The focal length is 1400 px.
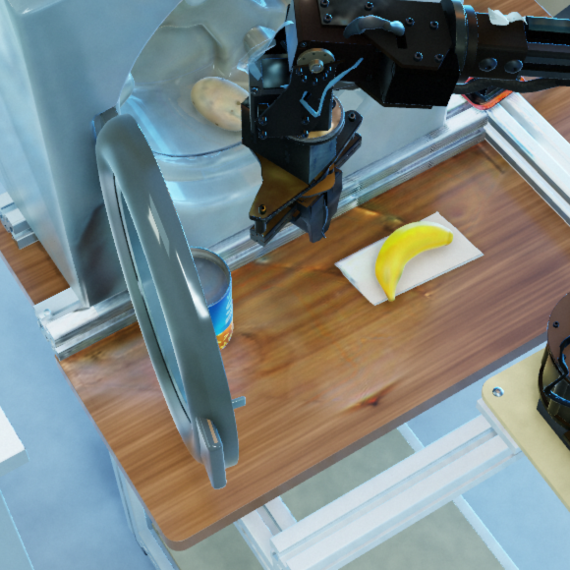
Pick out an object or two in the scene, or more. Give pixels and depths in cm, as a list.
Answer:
- beige potato (212, 91): 119.4 cm
- washing machine door (173, 293): 85.7 cm
- yellow banana (392, 255): 122.5 cm

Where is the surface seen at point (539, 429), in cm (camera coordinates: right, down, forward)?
(19.9, 11.4, 109.7)

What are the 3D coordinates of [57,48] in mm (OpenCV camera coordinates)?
(-153, -158, 941)

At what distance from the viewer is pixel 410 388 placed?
1.19 meters

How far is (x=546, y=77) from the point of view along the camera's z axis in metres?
0.77

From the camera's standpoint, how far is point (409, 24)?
733 mm

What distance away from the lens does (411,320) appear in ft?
4.01

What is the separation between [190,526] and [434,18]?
526 mm

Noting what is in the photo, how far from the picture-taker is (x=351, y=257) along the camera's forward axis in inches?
49.43

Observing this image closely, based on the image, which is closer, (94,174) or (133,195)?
(133,195)

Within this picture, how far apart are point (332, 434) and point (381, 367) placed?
7.8cm

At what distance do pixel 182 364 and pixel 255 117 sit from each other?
179 millimetres

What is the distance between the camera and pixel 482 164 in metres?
1.32

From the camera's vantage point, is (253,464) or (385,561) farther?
(385,561)

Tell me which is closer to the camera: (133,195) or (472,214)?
(133,195)

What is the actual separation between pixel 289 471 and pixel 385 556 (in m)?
0.64

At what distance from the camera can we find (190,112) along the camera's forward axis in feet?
4.00

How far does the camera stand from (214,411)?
884mm
